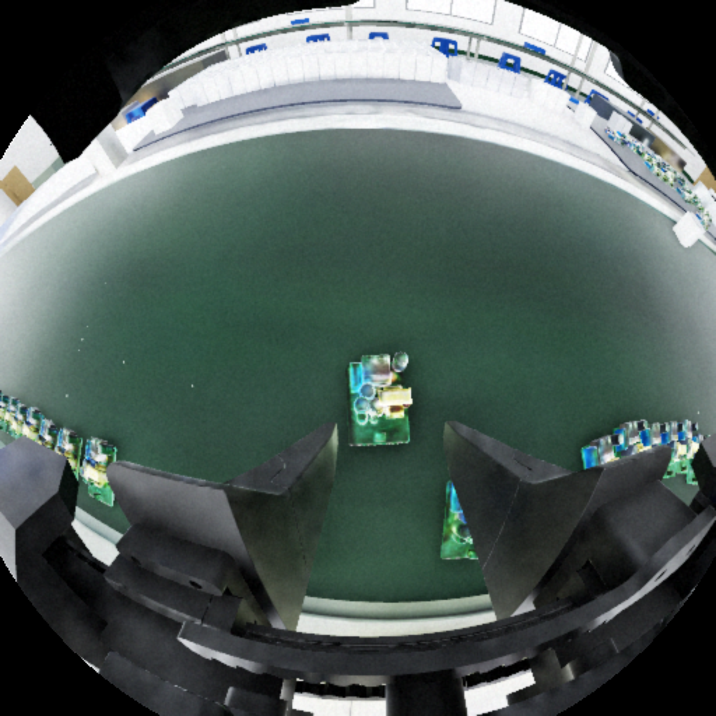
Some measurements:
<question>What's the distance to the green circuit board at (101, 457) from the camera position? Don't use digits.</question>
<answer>one hundred twenty-three millimetres</answer>
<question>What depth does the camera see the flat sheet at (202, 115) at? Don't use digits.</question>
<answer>two hundred seventy millimetres</answer>
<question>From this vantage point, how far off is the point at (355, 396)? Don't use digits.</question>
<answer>one hundred forty-one millimetres</answer>
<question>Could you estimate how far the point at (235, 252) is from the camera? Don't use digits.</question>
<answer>one hundred eighty-two millimetres</answer>
